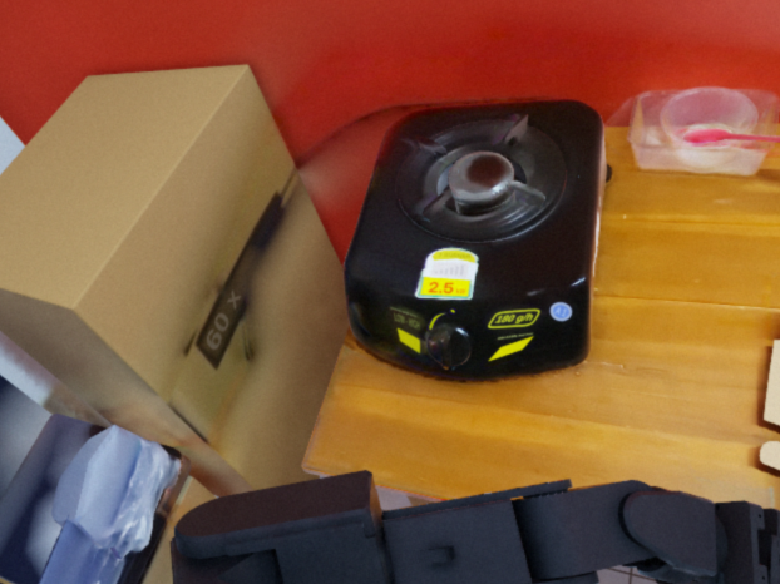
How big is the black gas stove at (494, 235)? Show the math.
True span ≈ 30.5 cm
Edges: (357, 218), (597, 249)
Span in pixels = √((597 − 357)² + (249 − 218)²) = 242 px
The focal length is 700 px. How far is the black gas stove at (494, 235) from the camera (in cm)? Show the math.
Distance = focal length × true span / span in pixels = 700 × 30.5 / 242 = 88.2 cm
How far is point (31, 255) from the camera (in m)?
1.061
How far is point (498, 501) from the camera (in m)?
0.536
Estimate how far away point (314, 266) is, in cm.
149.3
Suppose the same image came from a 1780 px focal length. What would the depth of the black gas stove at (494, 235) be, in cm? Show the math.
Distance = focal length × true span / span in pixels = 1780 × 30.5 / 242 = 224.3 cm
